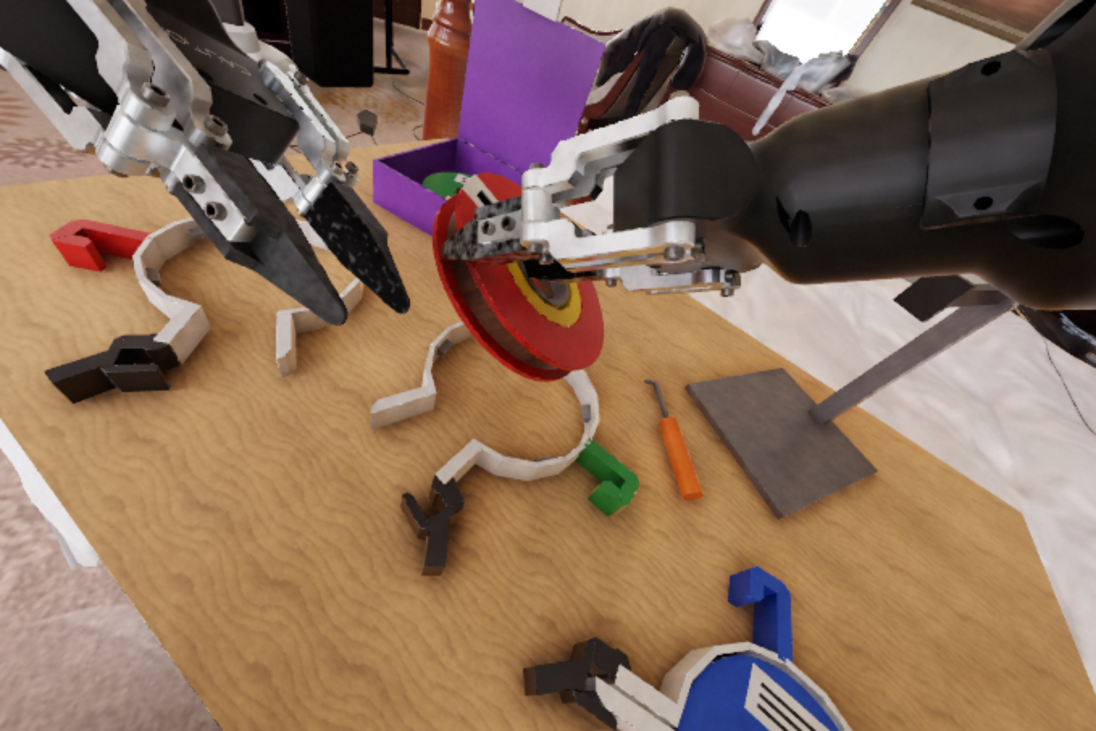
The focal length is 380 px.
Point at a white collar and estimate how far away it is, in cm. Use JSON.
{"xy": [635, 697], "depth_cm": 20.6}
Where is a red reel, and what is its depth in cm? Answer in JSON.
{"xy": [557, 357], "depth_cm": 19.6}
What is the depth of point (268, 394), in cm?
27.8
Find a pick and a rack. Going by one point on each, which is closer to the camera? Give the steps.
Pick: at (685, 476), depth ≈ 32.7 cm
Rack: at (793, 460), depth ≈ 38.9 cm
Comparison: 32.7 < 38.9
Answer: pick
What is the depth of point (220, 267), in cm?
34.1
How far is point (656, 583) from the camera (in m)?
0.274
